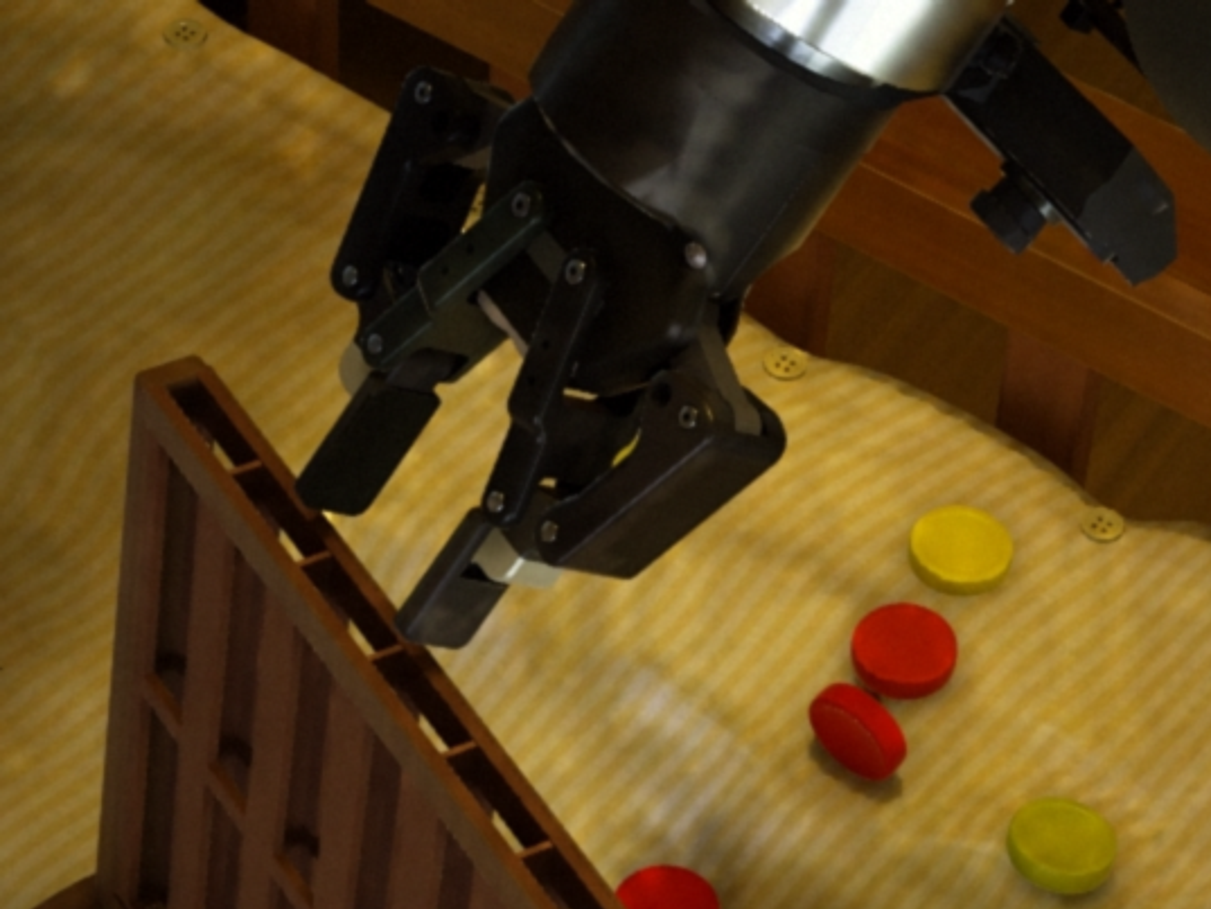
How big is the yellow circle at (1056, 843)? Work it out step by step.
Physical size ≈ 3.2 cm
Edges: (1008, 827), (1113, 862)
Apparent size = √((1113 - 1008)² + (862 - 827)²) = 111 px
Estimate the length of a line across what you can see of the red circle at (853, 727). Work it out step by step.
Physical size ≈ 3.2 cm
Edges: (818, 692), (897, 771)
Apparent size = √((897 - 818)² + (771 - 692)²) = 112 px
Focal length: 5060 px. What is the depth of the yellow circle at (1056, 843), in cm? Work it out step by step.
Depth = focal length × physical size / apparent size = 5060 × 3.2 / 111 = 145.9 cm
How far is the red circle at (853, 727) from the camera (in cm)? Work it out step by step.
Depth = focal length × physical size / apparent size = 5060 × 3.2 / 112 = 144.6 cm
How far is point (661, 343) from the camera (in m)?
1.15
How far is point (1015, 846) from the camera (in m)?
1.45
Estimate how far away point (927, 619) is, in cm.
152.1
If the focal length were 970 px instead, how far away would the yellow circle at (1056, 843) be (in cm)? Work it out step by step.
Depth = focal length × physical size / apparent size = 970 × 3.2 / 111 = 28.0 cm
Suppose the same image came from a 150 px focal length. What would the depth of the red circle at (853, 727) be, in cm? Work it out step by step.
Depth = focal length × physical size / apparent size = 150 × 3.2 / 112 = 4.3 cm
